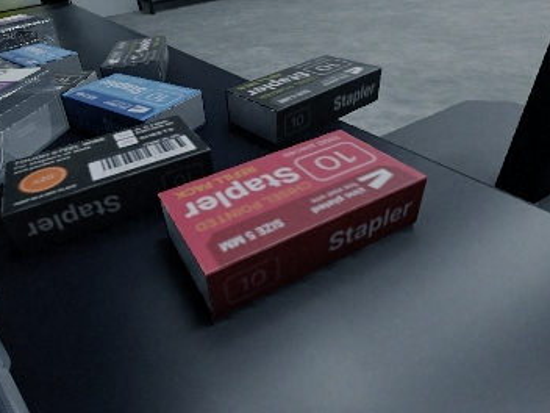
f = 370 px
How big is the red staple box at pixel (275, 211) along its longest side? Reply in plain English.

In the real world, the longest dimension of the red staple box at pixel (275, 211) is about 0.052 metres.

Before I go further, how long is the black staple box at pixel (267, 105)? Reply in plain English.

Taking its longest dimension, the black staple box at pixel (267, 105) measures about 0.057 metres.

